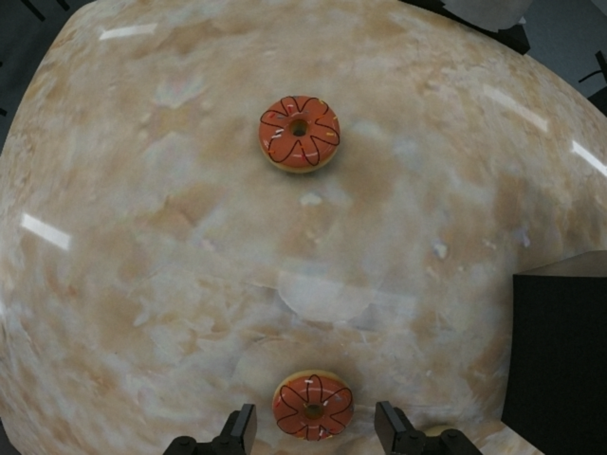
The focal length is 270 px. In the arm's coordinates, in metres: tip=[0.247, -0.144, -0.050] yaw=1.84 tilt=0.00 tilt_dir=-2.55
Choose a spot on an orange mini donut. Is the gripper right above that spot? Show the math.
Orange mini donut: at (299, 424)
Where the gripper would land: (314, 395)
Error right in the picture ≈ -0.011 m
Error up in the picture ≈ -0.010 m
Picture right, in the arm's axes = (cos(yaw), sin(yaw)) = (cos(1.84), sin(1.84)) = (-0.266, 0.964)
Picture up, in the arm's axes = (-sin(yaw), cos(yaw)) = (-0.964, -0.266)
Move = error right · picture right + error up · picture up = -0.011 · (-0.266, 0.964) + (-0.010) · (-0.964, -0.266) = (0.013, -0.008) m
Target = tip + move = (0.247, -0.144) + (0.013, -0.008) = (0.260, -0.152) m
Distance to move = √(0.013² + (-0.008)²) = 0.015 m
Lined up (within 0.02 m)? 0.015 < 0.02, so yes
